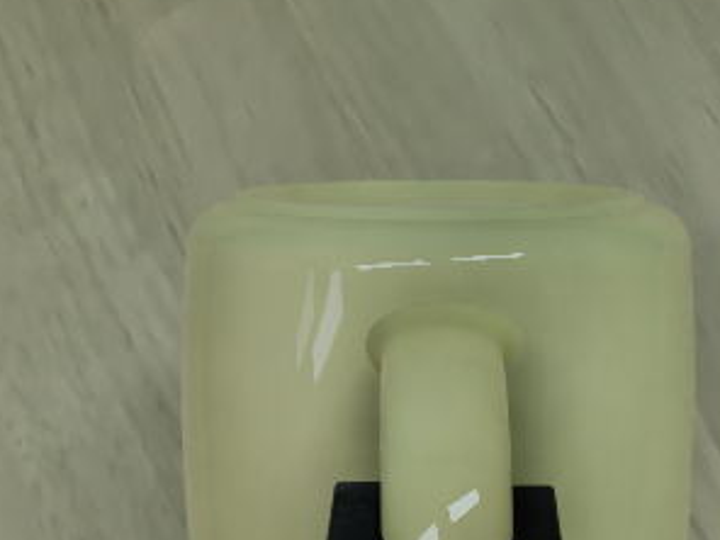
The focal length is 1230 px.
Input: Find the distance between the spot at pixel (699,361) and the camera. In centimetres, please. Digits only.
Output: 29.2
Input: what is distance between the spot at pixel (699,361) and the spot at pixel (512,492)
In centimetres, please. Digits only.
Output: 16.1
Input: what is distance of the spot at pixel (512,492) to the camera
In centimetres, please. Digits only.
Output: 14.5
Input: Determine the additional camera distance of the spot at pixel (405,166) over the spot at pixel (529,332). In centimetres, please. Digits only.
Output: 13.8
Input: Of the spot at pixel (587,86) and the spot at pixel (599,383), which has the smaller depth?
Output: spot at pixel (599,383)
Input: Find the depth of the spot at pixel (176,317). In centimetres, please. Digits only.
Output: 30.3
